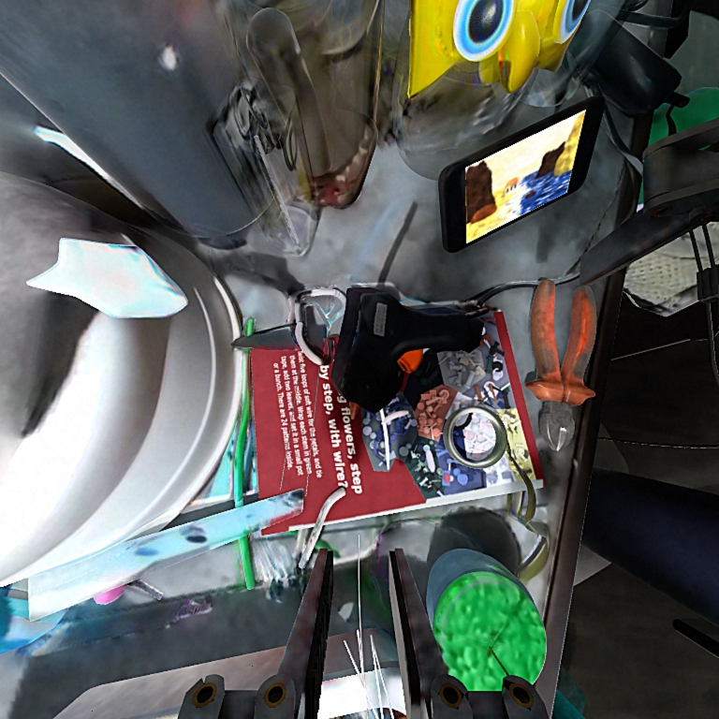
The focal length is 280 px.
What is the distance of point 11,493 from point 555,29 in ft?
1.290

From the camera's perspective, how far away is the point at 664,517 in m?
0.430

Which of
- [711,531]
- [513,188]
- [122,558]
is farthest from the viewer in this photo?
[711,531]

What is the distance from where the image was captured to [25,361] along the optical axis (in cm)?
14.8

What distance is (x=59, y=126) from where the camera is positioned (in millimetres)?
186

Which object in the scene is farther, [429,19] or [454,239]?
[454,239]

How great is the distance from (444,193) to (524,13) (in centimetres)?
10.0

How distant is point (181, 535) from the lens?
228mm

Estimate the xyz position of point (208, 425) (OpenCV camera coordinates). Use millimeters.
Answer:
(-125, 55, 232)

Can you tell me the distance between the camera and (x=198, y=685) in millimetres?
79

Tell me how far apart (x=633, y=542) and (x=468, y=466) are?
47.4 centimetres

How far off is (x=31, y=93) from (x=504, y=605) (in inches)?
16.54

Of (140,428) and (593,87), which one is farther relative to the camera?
(593,87)

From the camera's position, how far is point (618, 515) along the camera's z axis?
1.619 ft

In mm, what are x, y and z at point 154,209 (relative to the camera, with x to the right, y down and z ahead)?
(-184, -135, 252)

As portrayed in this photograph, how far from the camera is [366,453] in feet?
0.806

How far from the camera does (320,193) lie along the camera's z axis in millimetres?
288

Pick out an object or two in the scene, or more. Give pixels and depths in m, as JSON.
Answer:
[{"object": "black phone", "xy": [558, 154], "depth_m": 0.257}, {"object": "light blue ruler", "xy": [50, 601], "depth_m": 0.212}, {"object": "black glue gun", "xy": [361, 364], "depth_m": 0.234}]
